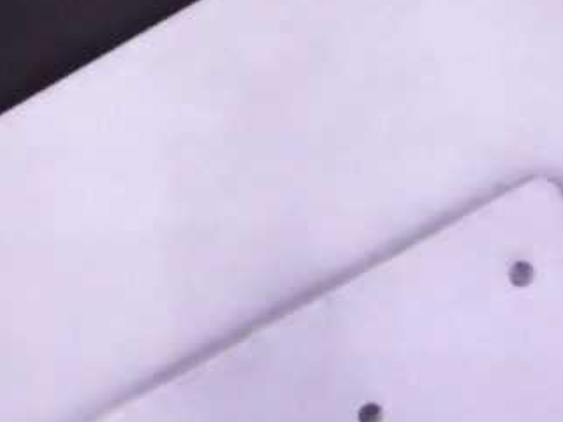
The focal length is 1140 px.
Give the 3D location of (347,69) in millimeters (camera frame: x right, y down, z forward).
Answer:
(10, -22, 174)

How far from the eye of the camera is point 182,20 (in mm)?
173

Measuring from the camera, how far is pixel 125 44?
0.569ft

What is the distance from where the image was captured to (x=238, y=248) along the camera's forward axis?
17.5 centimetres

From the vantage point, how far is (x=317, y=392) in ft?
0.55

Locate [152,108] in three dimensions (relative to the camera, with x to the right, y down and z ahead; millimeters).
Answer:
(-20, -16, 174)

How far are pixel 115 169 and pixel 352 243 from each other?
3.8 cm

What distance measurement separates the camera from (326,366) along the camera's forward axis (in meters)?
0.17

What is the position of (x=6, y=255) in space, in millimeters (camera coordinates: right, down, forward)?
(-43, 7, 175)

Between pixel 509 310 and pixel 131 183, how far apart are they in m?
0.06

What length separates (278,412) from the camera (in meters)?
0.17

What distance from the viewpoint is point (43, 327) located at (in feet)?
0.58

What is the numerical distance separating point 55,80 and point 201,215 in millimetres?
33

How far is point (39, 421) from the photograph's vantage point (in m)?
0.18

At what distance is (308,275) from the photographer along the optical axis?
0.18 metres
